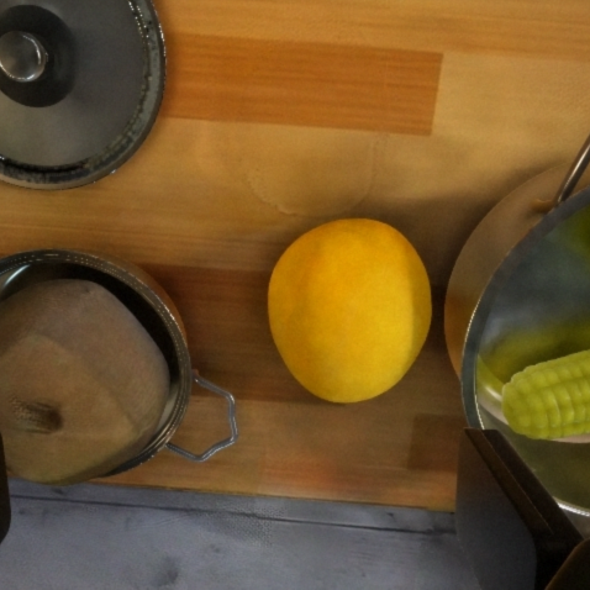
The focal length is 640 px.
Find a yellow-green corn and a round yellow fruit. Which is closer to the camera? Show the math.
Yellow-green corn: at (583, 391), depth ≈ 24.7 cm
Round yellow fruit: at (336, 291), depth ≈ 21.0 cm
Depths: 21.0 < 24.7
Closer to the camera: round yellow fruit
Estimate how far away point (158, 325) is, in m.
0.28
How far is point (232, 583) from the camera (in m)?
0.26
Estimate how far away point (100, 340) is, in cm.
22.7
